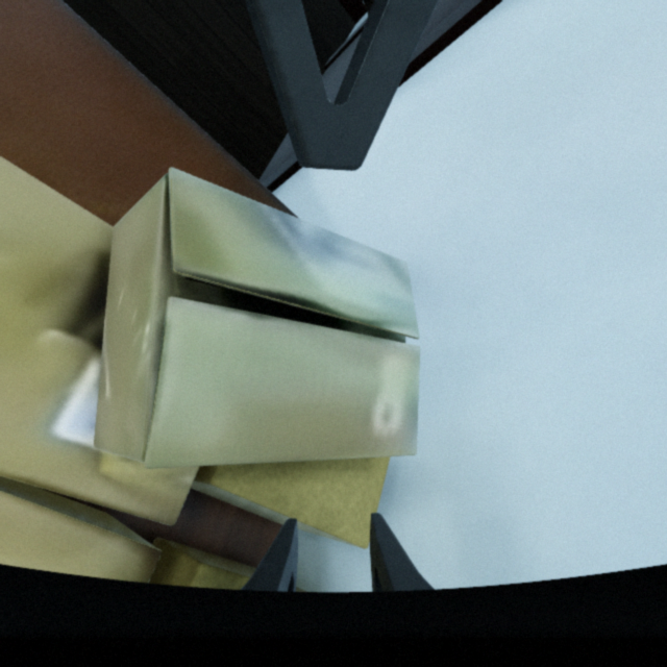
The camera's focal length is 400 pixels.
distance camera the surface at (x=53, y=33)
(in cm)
The z-distance from the camera to the surface at (x=53, y=33) is 25.4cm.

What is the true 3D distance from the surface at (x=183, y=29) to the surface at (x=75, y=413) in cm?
Measured point to point, the surface at (x=183, y=29) and the surface at (x=75, y=413) are 148.9cm apart.

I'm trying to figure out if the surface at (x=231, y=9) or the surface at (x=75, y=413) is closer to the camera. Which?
Between the surface at (x=75, y=413) and the surface at (x=231, y=9), the nearer to the camera turns out to be the surface at (x=75, y=413).

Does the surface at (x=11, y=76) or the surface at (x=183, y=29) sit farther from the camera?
From the camera's viewpoint, the farther of the surface at (x=11, y=76) and the surface at (x=183, y=29) is the surface at (x=183, y=29).

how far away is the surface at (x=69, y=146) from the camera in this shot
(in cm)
Relative to the camera, the surface at (x=69, y=146) sits at a depth of 24.8cm.

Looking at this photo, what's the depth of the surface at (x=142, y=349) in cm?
The surface at (x=142, y=349) sits 12.0cm from the camera.

